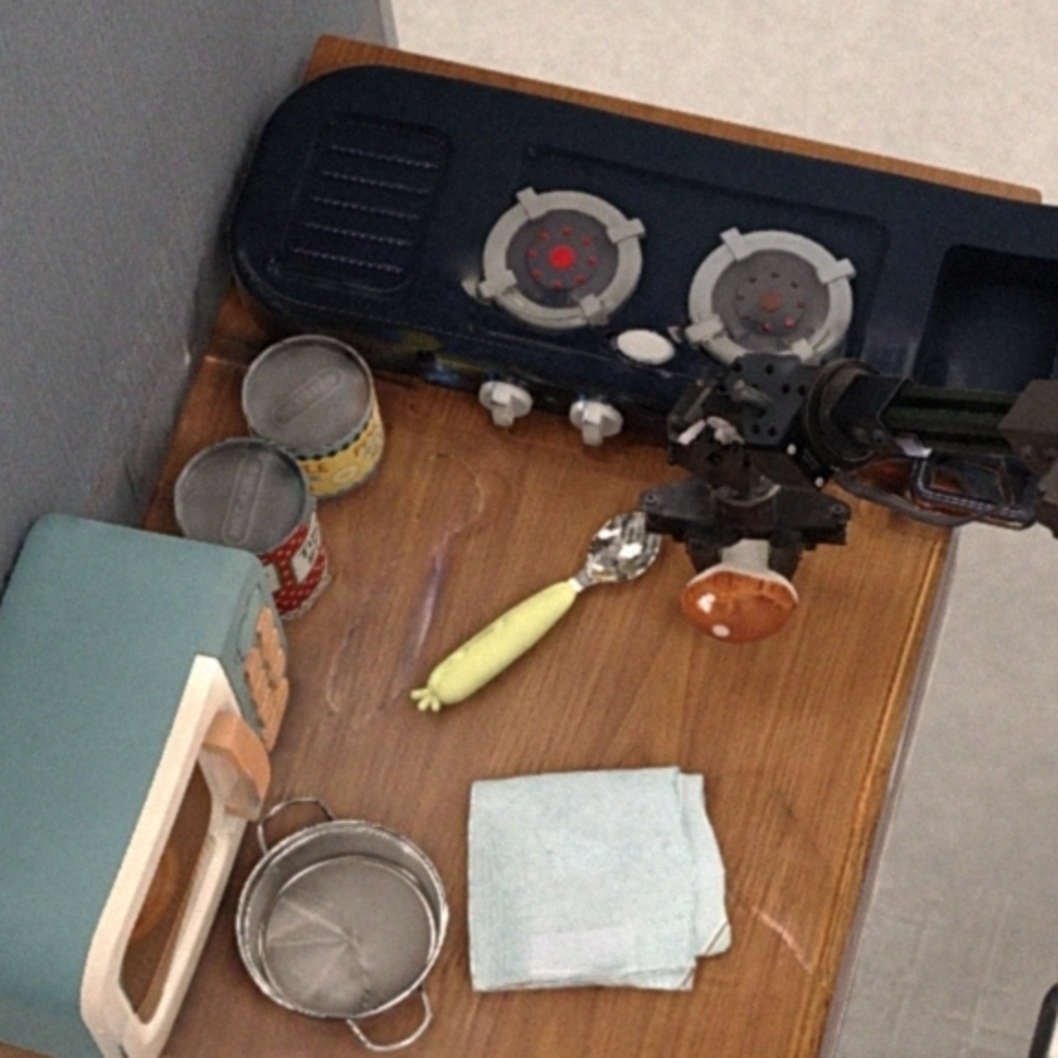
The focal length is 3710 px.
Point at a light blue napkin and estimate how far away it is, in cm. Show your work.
Pixel: (647, 917)
Opposite edges: (468, 879), (723, 877)
Apparent size = √((723 - 468)² + (879 - 877)²) = 255 px
Physical size ≈ 12.4 cm
Depth = focal length · physical size / apparent size = 3710 · 12.4 / 255 = 180.4 cm
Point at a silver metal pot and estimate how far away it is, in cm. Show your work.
Pixel: (307, 922)
Opposite edges: (246, 884), (437, 962)
Apparent size = √((437 - 246)² + (962 - 884)²) = 206 px
Physical size ≈ 10.1 cm
Depth = focal length · physical size / apparent size = 3710 · 10.1 / 206 = 181.9 cm
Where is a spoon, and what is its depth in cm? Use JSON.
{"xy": [515, 632], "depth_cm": 185.5}
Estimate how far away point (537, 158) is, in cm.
194.6
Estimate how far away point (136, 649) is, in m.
1.70
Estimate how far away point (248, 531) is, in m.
1.81
